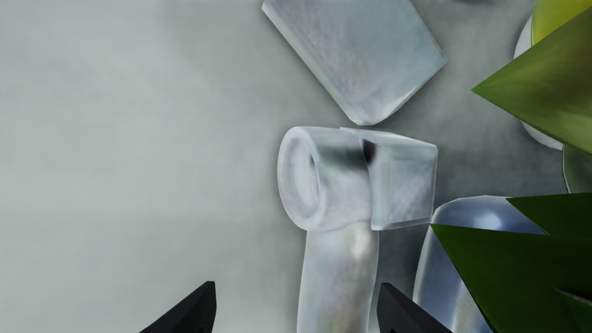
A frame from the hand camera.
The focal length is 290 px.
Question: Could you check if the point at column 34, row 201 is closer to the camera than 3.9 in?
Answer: Nope

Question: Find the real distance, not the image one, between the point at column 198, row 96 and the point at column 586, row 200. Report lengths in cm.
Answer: 16.0 cm

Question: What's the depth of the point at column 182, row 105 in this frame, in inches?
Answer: 5.7 in

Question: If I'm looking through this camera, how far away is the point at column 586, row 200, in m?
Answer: 0.093 m

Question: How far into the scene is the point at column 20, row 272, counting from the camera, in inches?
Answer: 5.4 in

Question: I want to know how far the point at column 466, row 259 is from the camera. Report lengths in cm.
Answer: 4.9 cm

